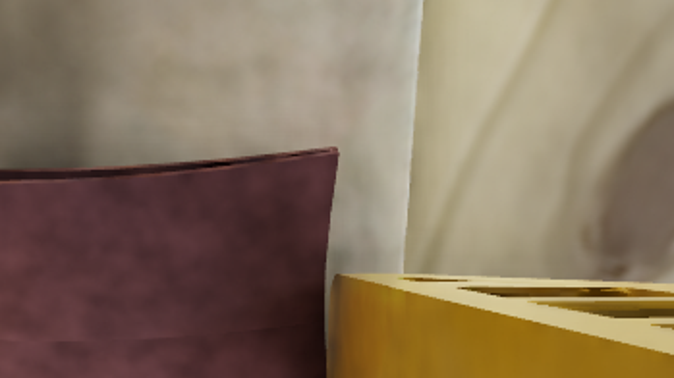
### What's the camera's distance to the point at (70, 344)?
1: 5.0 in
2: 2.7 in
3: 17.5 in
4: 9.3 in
2: 2.7 in

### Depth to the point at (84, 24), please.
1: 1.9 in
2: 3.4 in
2: 3.4 in

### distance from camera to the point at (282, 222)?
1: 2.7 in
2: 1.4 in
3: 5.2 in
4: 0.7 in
1: 2.7 in

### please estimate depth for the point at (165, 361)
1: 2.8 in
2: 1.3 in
1: 2.8 in

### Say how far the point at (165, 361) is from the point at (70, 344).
0.3 in.

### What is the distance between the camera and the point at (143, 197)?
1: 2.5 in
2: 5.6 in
1: 2.5 in

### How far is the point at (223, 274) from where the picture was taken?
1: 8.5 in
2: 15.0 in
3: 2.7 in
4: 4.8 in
3: 2.7 in

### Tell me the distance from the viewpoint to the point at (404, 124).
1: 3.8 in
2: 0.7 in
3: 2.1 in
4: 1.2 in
1: 3.8 in

